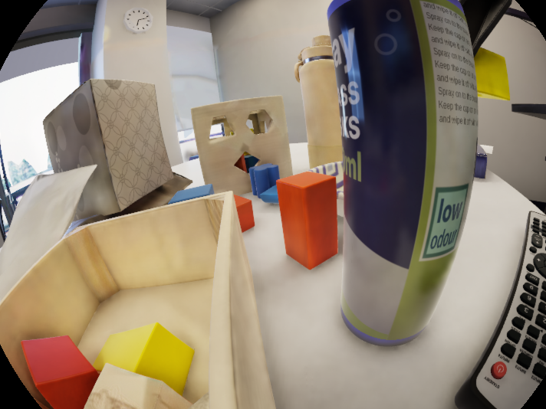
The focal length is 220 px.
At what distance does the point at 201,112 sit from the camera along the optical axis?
27.0 centimetres

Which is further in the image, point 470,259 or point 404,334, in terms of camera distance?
point 470,259

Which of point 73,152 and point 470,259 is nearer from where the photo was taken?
point 470,259

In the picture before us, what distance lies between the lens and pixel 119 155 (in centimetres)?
16.4

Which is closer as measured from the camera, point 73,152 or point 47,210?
point 47,210

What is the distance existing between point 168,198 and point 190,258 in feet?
0.460

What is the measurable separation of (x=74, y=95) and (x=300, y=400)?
277mm

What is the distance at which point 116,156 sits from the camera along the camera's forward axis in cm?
16.0

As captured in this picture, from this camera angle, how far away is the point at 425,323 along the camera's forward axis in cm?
6.7

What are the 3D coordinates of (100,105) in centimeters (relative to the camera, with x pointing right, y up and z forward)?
(-15.5, 8.8, 13.5)

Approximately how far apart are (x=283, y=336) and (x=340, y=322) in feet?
0.100

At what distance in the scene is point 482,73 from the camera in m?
0.065

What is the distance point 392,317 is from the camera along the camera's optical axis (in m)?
0.065

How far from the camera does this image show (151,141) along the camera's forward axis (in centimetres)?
21.7

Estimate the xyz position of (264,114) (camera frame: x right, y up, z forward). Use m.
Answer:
(-0.017, 0.167, 0.377)

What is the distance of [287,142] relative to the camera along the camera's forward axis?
32.4cm

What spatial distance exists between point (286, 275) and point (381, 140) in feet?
0.378
